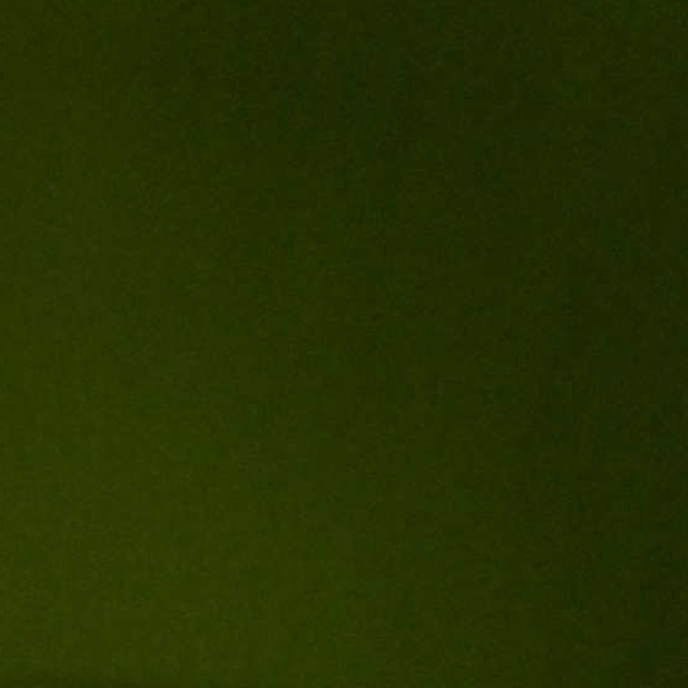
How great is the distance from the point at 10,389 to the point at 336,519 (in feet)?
0.115

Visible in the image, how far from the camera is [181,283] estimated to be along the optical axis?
1.465 ft

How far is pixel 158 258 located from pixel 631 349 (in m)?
0.050

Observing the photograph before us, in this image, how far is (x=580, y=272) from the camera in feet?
1.416

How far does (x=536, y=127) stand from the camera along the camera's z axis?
0.434m

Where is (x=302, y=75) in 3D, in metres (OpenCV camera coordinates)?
(-0.004, -0.026, 0.442)

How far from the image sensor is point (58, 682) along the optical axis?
1.481ft

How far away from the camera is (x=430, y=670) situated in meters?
0.442

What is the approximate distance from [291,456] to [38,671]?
34 mm

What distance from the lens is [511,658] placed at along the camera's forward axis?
0.437 metres

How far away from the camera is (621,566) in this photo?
430 mm

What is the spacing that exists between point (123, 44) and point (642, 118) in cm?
5.4

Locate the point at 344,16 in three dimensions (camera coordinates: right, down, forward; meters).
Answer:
(0.000, -0.032, 0.439)

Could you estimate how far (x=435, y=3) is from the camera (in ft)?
1.430

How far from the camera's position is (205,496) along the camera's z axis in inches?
17.64

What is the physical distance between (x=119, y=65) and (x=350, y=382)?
0.127ft

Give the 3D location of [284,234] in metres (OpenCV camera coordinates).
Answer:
(-0.006, -0.011, 0.444)
